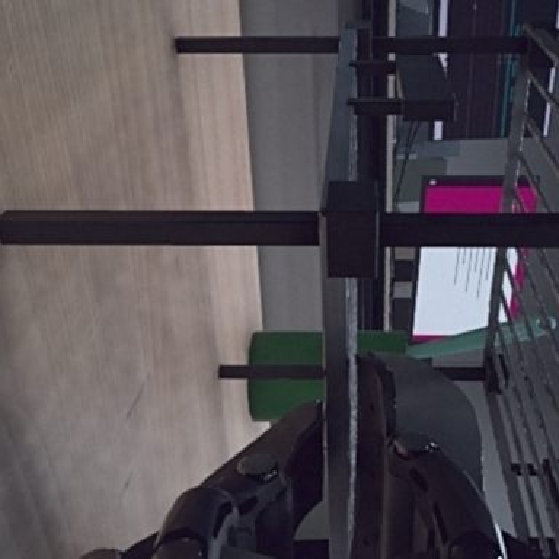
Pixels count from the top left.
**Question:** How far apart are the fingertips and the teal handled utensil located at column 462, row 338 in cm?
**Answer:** 30.6

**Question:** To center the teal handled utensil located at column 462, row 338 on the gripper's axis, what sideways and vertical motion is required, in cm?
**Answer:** 8.1 to the right, then 9.5 down

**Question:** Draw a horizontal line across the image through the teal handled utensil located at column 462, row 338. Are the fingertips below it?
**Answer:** yes

